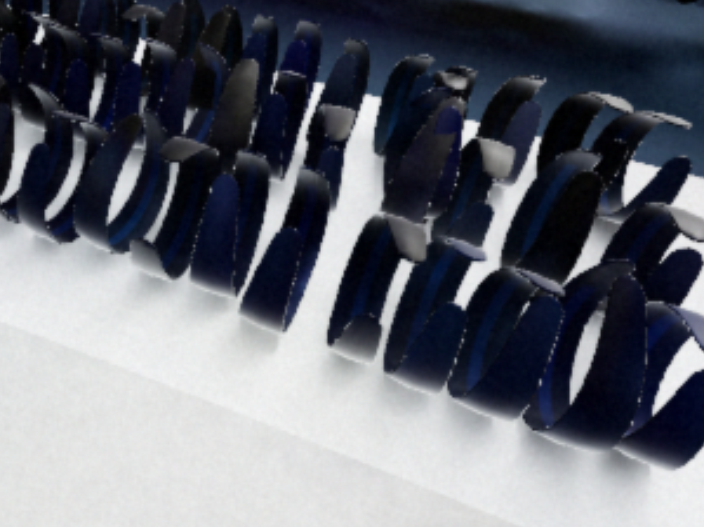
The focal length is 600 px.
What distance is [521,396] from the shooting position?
1.658 ft

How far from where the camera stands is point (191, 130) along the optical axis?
2.371ft

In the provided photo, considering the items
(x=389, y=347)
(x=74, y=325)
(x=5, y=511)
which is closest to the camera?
(x=5, y=511)

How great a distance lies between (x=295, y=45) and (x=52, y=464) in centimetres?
50.5

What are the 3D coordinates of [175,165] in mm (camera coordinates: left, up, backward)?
(210, 114, -683)

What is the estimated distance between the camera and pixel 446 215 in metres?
0.734

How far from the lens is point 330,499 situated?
481 millimetres

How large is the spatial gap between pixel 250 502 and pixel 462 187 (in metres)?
0.421

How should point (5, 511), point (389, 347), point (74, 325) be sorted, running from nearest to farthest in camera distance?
point (5, 511), point (74, 325), point (389, 347)

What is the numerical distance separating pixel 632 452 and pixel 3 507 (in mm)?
446

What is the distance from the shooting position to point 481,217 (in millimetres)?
610

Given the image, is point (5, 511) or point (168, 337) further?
point (168, 337)

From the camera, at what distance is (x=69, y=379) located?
0.466 meters

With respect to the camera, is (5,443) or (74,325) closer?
(5,443)

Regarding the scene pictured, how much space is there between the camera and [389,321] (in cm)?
61.4

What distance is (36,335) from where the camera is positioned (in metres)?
0.481

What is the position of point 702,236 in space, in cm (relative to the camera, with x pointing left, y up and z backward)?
(-25.5, 3.2, -59.6)

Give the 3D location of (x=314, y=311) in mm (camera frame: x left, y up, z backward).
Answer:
(44, -42, -594)

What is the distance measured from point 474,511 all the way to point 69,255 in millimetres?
387

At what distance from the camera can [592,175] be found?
0.603 meters

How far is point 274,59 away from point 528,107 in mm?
308

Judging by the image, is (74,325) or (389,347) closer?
(74,325)

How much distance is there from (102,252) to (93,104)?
27.6 centimetres
